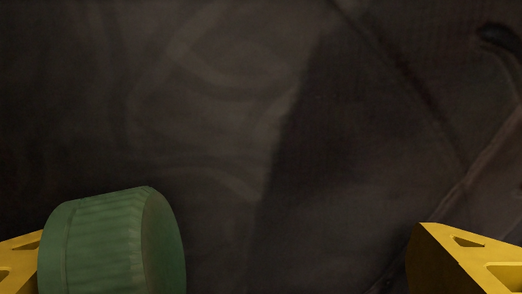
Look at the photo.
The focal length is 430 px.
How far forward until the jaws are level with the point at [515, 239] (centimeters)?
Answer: 0.7 cm ahead.
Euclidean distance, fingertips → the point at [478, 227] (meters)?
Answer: 0.056 m in a straight line.
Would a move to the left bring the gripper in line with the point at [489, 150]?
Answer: no
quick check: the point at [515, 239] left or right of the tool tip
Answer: I'd say right.
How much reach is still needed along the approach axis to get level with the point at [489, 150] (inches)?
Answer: Estimated 0.2 in.
